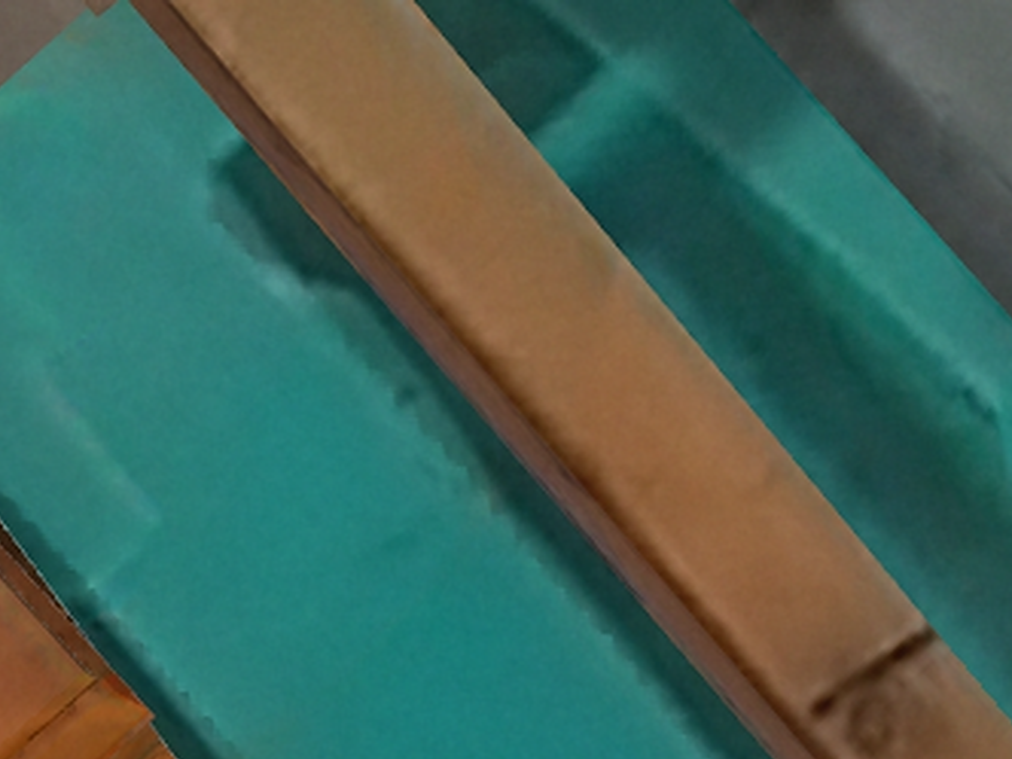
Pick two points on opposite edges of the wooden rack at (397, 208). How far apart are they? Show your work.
Real size ≈ 4.2 cm
Edges: (618, 576), (776, 441)
Size in pixels = √((776 − 618)² + (576 − 441)²) = 208 px
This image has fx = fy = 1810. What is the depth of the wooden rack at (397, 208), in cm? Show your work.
Distance = focal length × real size / size in pixels = 1810 × 4.2 / 208 = 36.5 cm
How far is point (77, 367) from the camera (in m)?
0.556
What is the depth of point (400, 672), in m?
0.564
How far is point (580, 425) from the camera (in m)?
0.359
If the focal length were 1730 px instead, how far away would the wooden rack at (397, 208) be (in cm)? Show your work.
Distance = focal length × real size / size in pixels = 1730 × 4.2 / 208 = 34.9 cm
